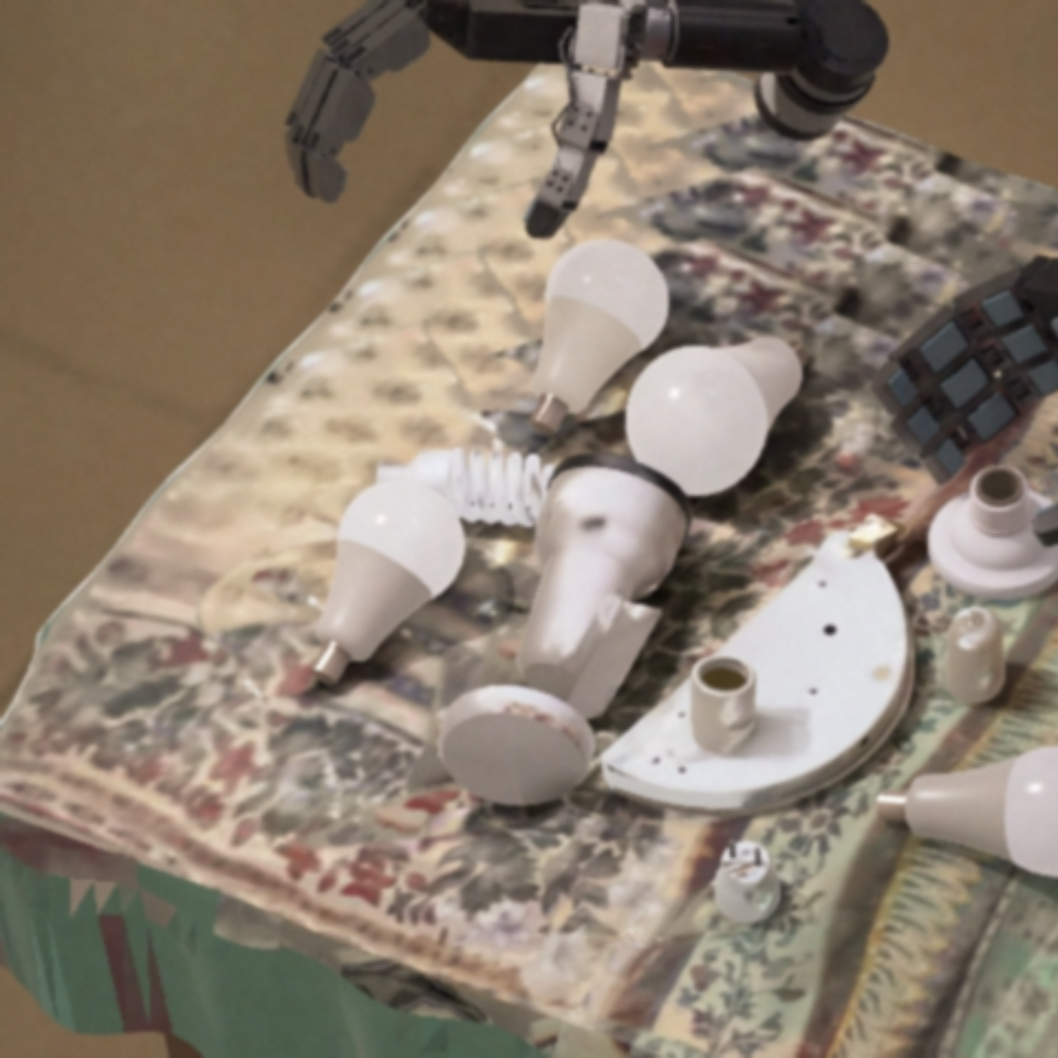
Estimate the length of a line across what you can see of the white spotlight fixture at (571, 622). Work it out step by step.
Physical span ≈ 25.9 cm
Endpoints: (492, 802), (642, 463)
Apparent span = √((642 - 492)² + (802 - 463)²) = 371 px
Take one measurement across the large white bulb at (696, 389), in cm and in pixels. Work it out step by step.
Physical span ≈ 9.3 cm
Endpoints: (652, 363), (766, 431)
Apparent span = √((766 - 652)² + (431 - 363)²) = 133 px
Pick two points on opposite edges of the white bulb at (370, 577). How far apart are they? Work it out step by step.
Physical span ≈ 7.2 cm
Endpoints: (337, 539), (405, 617)
Apparent span = √((405 - 337)² + (617 - 539)²) = 103 px
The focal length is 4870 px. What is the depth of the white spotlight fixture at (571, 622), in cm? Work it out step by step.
Distance from the camera = focal length · physical span / apparent span = 4870 · 25.9 / 371 = 340.0 cm
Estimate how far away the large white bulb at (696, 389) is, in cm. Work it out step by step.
Distance from the camera = focal length · physical span / apparent span = 4870 · 9.3 / 133 = 340.5 cm
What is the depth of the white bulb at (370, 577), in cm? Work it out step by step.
Distance from the camera = focal length · physical span / apparent span = 4870 · 7.2 / 103 = 340.4 cm
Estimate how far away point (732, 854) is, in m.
3.180
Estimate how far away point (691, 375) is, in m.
3.375
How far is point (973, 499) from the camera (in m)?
3.344
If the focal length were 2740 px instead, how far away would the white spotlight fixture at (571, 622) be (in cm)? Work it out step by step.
Distance from the camera = focal length · physical span / apparent span = 2740 · 25.9 / 371 = 191.3 cm
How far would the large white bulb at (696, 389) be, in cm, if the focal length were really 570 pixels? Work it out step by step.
Distance from the camera = focal length · physical span / apparent span = 570 · 9.3 / 133 = 39.9 cm
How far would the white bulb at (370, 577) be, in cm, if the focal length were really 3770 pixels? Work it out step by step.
Distance from the camera = focal length · physical span / apparent span = 3770 · 7.2 / 103 = 263.5 cm
